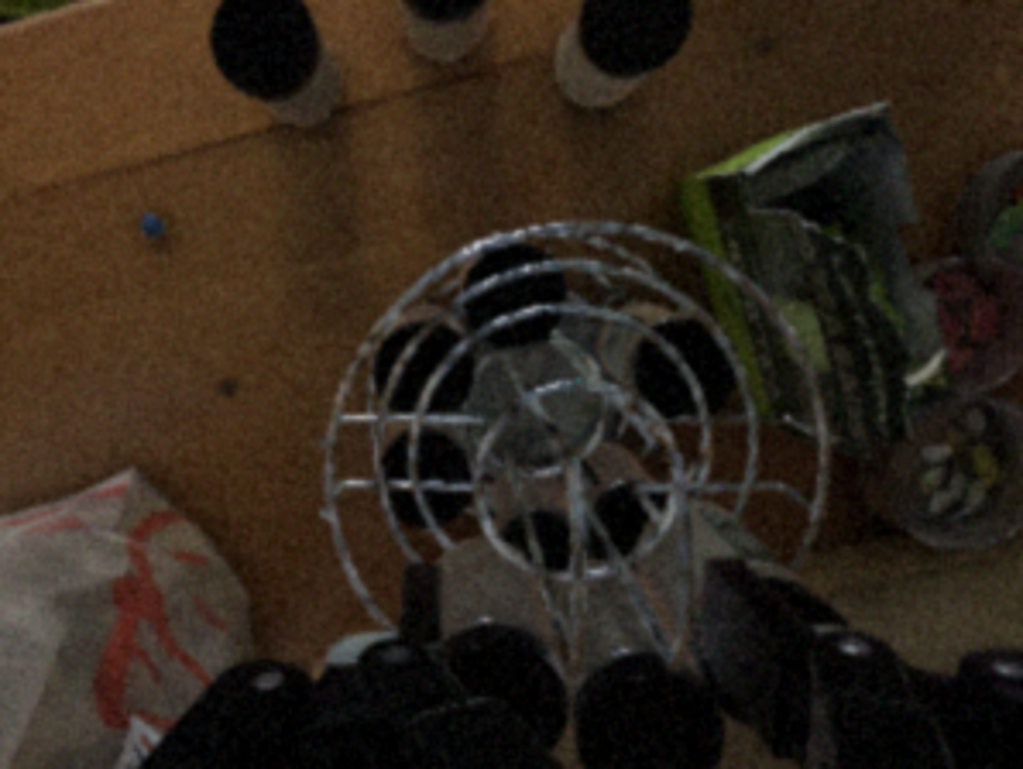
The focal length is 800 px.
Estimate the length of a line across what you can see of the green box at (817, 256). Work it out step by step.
Physical size: about 13.4 cm
Edge pixels: (778, 137), (881, 446)
Size in pixels = sqrt((881 - 778)^2 + (446 - 137)^2) = 326 px
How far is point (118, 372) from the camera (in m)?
0.456
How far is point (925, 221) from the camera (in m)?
0.424
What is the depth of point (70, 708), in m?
0.276
